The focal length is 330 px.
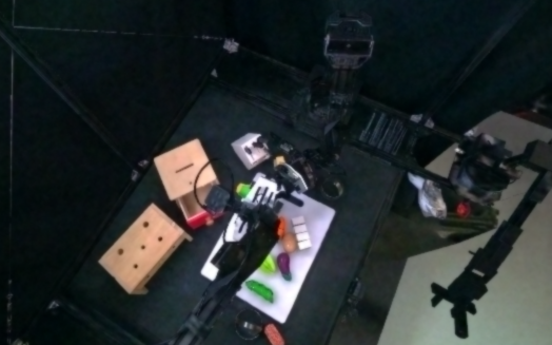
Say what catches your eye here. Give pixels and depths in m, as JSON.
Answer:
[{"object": "wooden bench", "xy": [122, 249], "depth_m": 0.901}]

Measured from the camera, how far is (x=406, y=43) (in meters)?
0.946

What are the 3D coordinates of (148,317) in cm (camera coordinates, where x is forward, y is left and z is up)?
(93.4, 36.7, -40.9)

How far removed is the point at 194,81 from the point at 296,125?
400mm

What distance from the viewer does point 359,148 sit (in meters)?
1.140

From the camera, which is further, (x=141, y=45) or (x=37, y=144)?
(x=141, y=45)

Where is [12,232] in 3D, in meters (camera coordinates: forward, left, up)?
(0.685, 0.587, -0.133)

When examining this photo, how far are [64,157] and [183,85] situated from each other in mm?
488

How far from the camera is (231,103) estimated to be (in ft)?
3.900

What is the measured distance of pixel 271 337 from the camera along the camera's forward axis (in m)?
0.906

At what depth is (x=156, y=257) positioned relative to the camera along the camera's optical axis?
2.844ft

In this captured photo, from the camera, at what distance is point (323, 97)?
1.035 m

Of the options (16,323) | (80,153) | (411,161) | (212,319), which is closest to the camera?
(212,319)

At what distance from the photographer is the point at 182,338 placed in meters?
0.531

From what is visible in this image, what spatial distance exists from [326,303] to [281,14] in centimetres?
87.2

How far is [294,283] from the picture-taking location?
38.53 inches

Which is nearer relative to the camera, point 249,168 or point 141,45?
point 141,45

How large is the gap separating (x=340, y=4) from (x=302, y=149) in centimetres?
45.8
